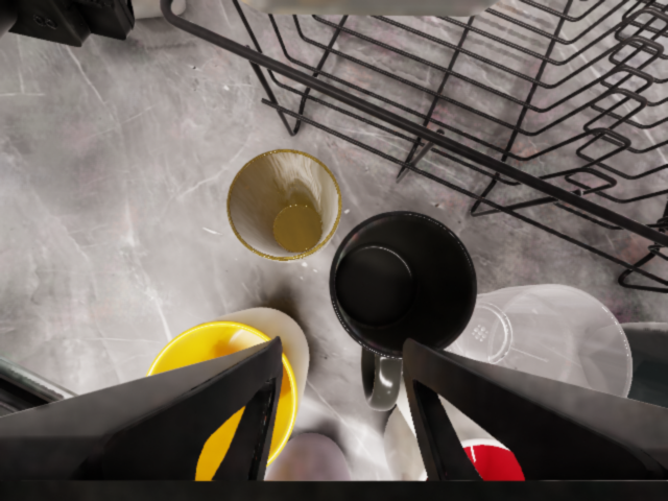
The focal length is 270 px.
Left/right offset of the black dish rack at (313, 82) with respect to the end effector, in metres?
0.014 metres left.
Check which is nearer my gripper tips — the black cup at (409, 254) or pixel (143, 359).
(A) pixel (143, 359)
(B) the black cup at (409, 254)
B
How far are the fingers' ends from the brown glass cup at (278, 220)?
(A) 0.284 metres
(B) 0.470 metres
(C) 0.172 metres
C
What's the forward offset of the black dish rack at (313, 82) from the fingertips along the tool axis?
(A) 0.502 metres
(B) 0.062 metres
(C) 0.124 metres
(D) 0.250 metres
B
Range to pixel (106, 69)?
(A) 0.266 metres
(B) 0.125 metres
A
By how much should the gripper move forward to bring its tips level with pixel (176, 194)?
(A) 1.566 metres
(B) 0.168 metres
(C) 0.745 metres
(D) 0.354 metres
B
